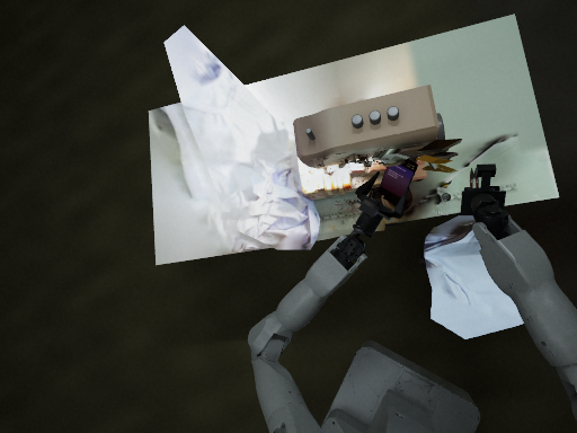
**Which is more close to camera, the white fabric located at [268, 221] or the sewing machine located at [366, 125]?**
The sewing machine

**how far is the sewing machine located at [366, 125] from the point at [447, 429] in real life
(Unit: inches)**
48.4 inches

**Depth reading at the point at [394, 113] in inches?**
34.2 inches

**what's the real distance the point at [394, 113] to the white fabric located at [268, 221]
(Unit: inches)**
21.4 inches

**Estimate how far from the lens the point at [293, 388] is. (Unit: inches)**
42.1 inches

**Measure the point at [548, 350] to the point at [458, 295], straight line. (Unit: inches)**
16.2 inches

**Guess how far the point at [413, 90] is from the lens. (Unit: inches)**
35.1 inches

